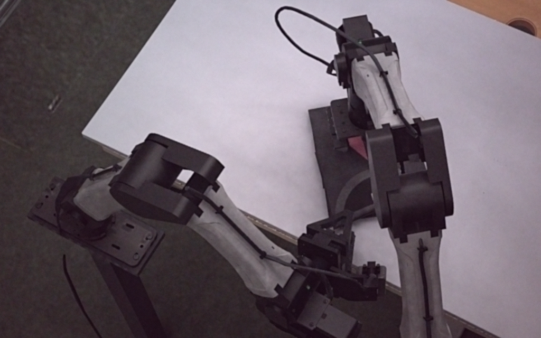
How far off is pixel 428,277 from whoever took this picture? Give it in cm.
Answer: 147 cm.
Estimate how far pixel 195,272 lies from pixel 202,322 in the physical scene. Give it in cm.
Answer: 11 cm.
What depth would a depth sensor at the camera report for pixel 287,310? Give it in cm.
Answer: 152 cm.
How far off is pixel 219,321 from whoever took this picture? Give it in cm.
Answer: 240 cm.
